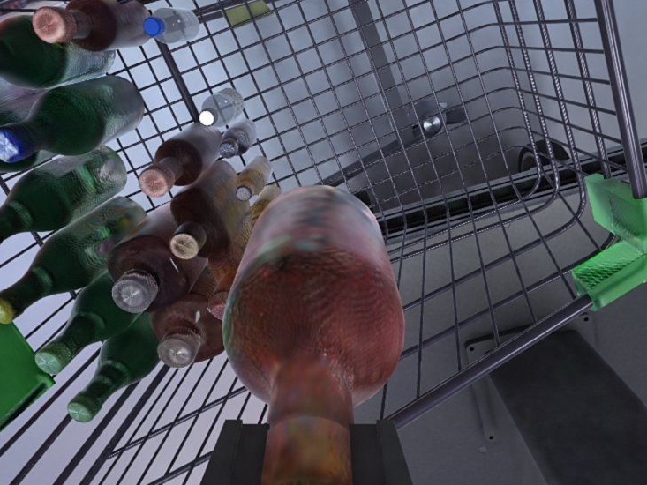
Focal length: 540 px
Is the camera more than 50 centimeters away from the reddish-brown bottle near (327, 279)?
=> Nope
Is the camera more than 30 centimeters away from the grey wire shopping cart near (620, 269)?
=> Yep
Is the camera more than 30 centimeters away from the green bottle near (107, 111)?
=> Yep
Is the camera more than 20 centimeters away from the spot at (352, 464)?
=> Nope
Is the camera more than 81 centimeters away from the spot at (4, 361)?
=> Nope
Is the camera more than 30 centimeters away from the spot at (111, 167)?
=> Yep
